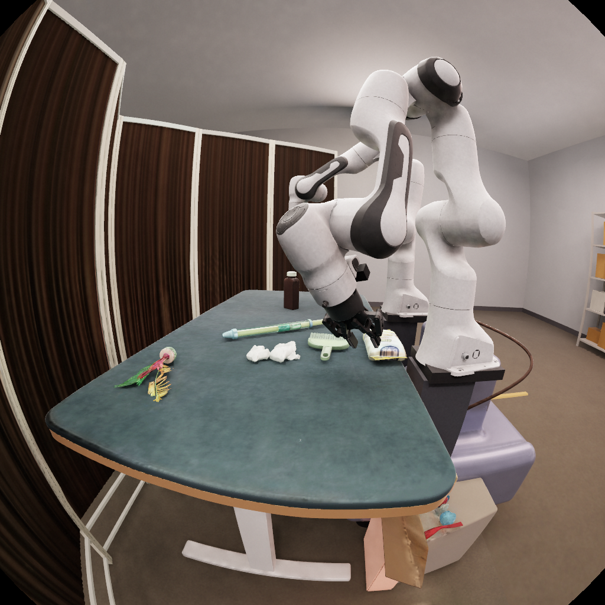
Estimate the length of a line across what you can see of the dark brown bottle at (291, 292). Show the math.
Physical size ~ 14.0 cm
Endpoints: (291, 276), (291, 309)
Size in the image = 309 - 276 = 33 px
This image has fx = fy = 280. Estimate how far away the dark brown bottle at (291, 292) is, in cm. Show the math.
Distance from the camera = focal length * physical size / size in the image = 280 * 14.0 / 33 = 118.8 cm
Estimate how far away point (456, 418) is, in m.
0.58
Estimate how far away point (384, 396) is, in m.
0.51
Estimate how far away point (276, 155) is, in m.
1.73
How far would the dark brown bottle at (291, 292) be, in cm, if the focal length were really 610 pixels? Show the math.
Distance from the camera = focal length * physical size / size in the image = 610 * 14.0 / 33 = 258.8 cm
